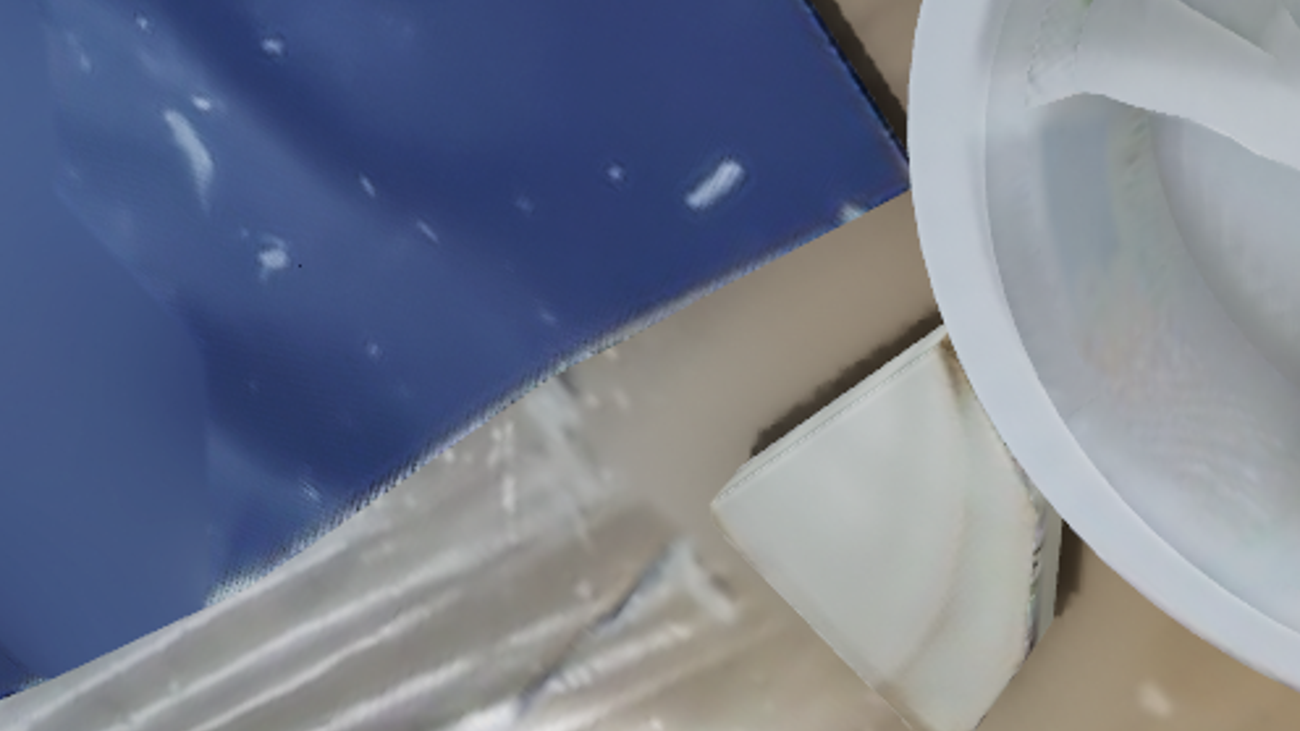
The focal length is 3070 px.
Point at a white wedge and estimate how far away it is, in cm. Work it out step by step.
Position in the image: (837, 501)
Edge pixels: (817, 412), (1037, 643)
Apparent size = √((1037 − 817)² + (643 − 412)²) = 319 px
Real size ≈ 3.1 cm
Depth = focal length × real size / apparent size = 3070 × 3.1 / 319 = 29.8 cm
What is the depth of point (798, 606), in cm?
31.3
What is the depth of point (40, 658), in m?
0.393
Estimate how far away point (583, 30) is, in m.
0.290
